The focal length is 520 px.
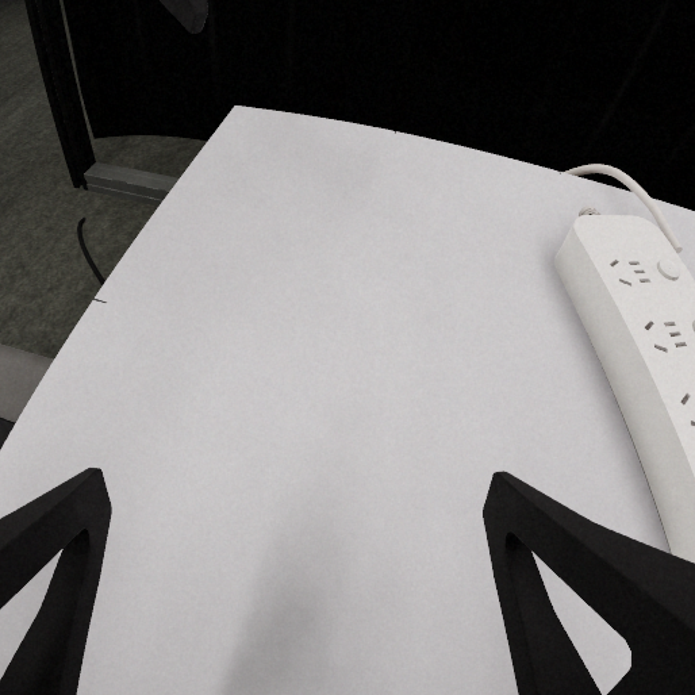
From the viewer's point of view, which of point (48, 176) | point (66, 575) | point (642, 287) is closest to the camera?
point (66, 575)

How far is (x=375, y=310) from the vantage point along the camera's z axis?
25.6 cm

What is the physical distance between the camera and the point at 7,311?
3.296ft

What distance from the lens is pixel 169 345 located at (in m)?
0.233

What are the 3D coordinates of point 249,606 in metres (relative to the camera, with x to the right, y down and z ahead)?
(-0.034, 0.095, 0.171)

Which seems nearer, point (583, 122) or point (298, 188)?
point (298, 188)

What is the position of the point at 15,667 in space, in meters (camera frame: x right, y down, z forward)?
(-0.065, 0.067, 0.076)

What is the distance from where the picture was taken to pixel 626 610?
6.3 cm

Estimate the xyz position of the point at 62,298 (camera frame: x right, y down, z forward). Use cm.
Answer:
(-63.9, -10.0, 104.4)

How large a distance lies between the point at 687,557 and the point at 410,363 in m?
0.156

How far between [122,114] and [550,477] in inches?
61.45

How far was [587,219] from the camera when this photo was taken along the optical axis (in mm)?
268

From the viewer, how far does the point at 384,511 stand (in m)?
0.197

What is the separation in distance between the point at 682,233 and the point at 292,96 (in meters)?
1.083

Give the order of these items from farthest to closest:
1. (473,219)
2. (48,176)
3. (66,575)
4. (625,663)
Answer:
(48,176)
(473,219)
(625,663)
(66,575)

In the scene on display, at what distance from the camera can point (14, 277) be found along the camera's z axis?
1.063 metres

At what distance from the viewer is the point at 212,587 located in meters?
0.174

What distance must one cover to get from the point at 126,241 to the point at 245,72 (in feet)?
1.709

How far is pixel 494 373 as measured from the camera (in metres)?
0.239

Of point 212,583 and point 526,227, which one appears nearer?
point 212,583

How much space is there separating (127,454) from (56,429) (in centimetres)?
3.7

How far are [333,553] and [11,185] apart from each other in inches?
61.49

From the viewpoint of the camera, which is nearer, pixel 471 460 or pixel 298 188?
pixel 471 460
